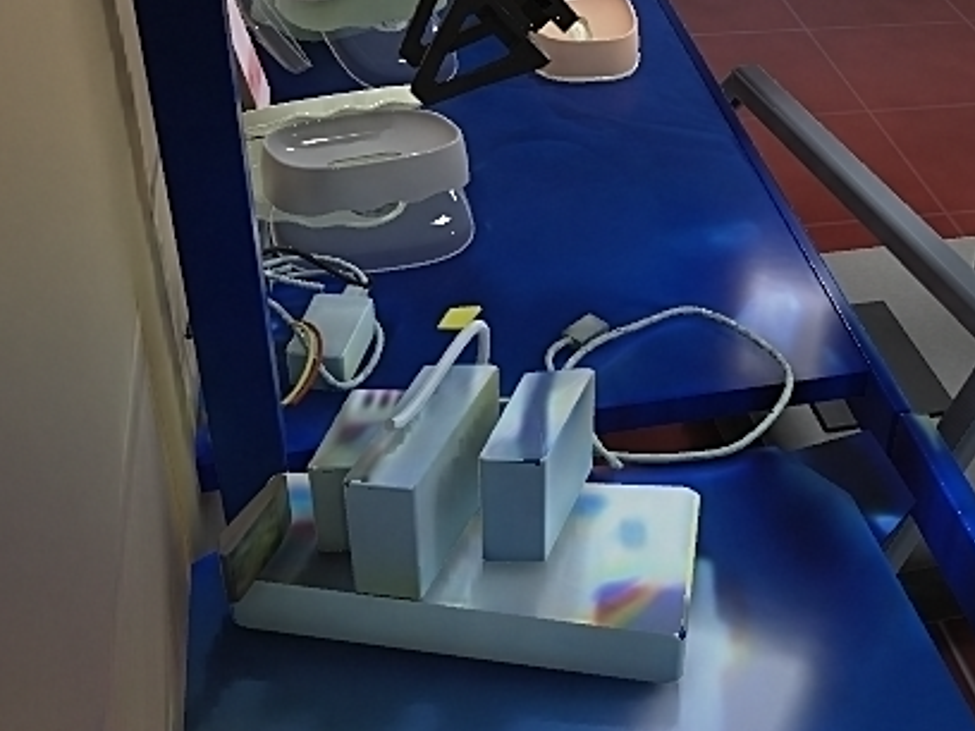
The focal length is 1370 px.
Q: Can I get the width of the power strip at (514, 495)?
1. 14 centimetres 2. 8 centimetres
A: 1
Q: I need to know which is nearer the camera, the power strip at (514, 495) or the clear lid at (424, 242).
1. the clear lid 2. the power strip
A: 2
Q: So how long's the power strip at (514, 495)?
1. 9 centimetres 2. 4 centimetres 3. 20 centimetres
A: 3
